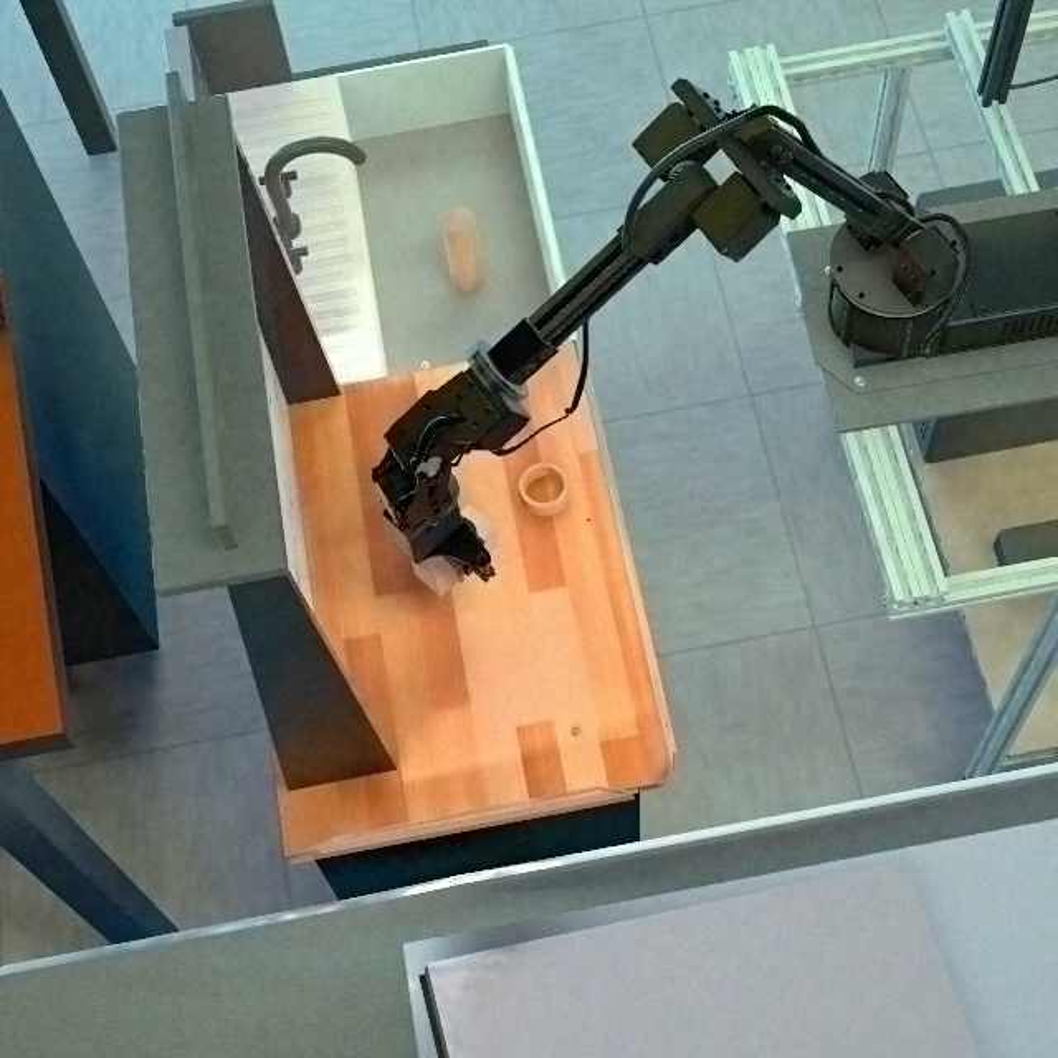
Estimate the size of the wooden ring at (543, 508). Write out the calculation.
Actual size ~ 4.4 cm
Edges: (544, 462), (544, 515)
Apparent size = 515 - 462 = 53 px
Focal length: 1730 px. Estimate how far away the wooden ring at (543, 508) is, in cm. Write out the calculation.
Depth = focal length * actual size / apparent size = 1730 * 4.4 / 53 = 143.6 cm
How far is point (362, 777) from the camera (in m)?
1.300
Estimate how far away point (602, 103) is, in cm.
227.1
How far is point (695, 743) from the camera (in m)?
1.864
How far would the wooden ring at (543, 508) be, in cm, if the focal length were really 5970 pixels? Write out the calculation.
Depth = focal length * actual size / apparent size = 5970 * 4.4 / 53 = 495.6 cm
